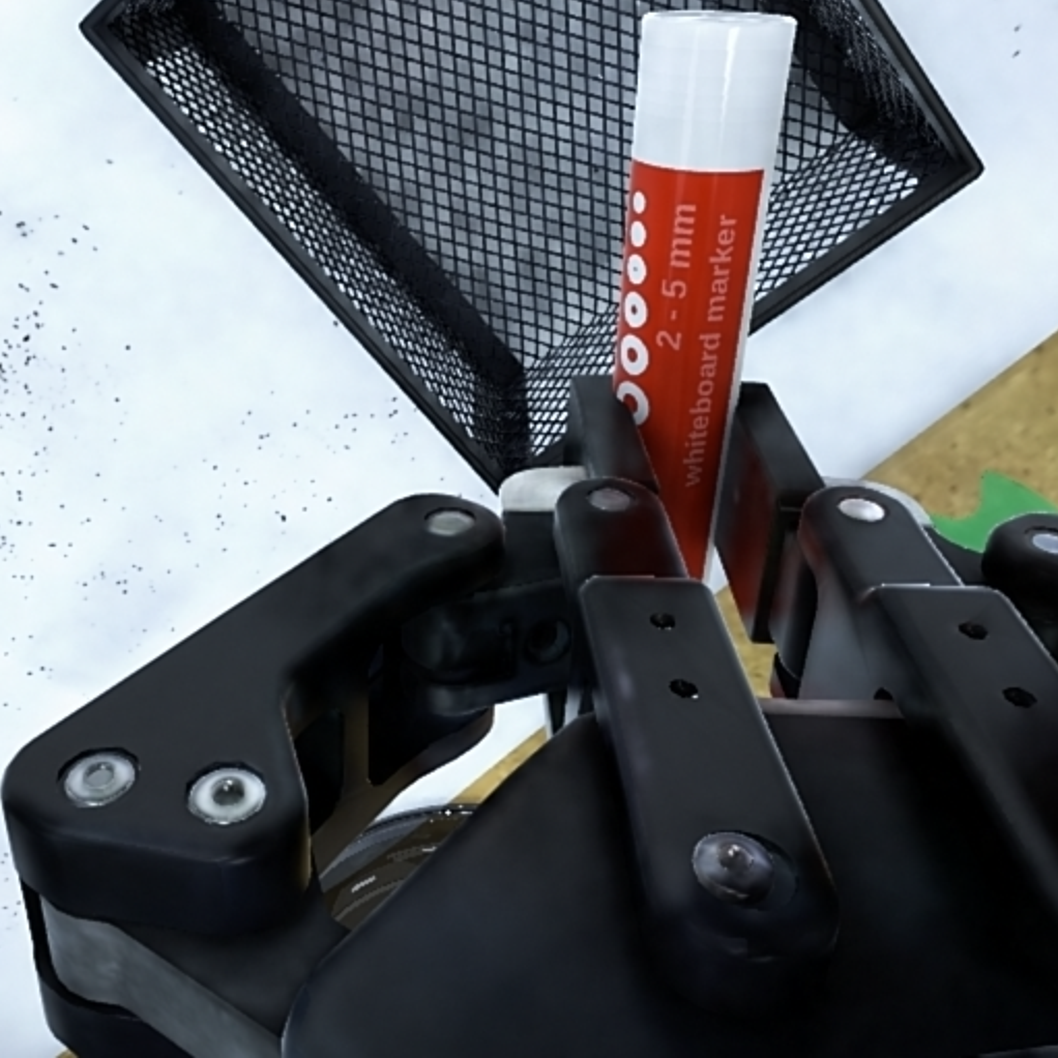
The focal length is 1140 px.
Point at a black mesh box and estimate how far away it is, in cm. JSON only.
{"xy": [874, 108], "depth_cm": 23.5}
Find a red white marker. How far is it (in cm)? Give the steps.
Location: (694, 243)
Edges: (621, 281), (753, 301)
Size in pixels = sqrt((753 - 621)^2 + (301 - 281)^2) = 134 px
Actual size: about 1.7 cm
Distance from the camera = focal length * actual size / size in pixels = 1140 * 1.7 / 134 = 14.5 cm
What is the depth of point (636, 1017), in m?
0.070
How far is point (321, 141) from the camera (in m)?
0.245
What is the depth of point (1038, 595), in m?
0.116
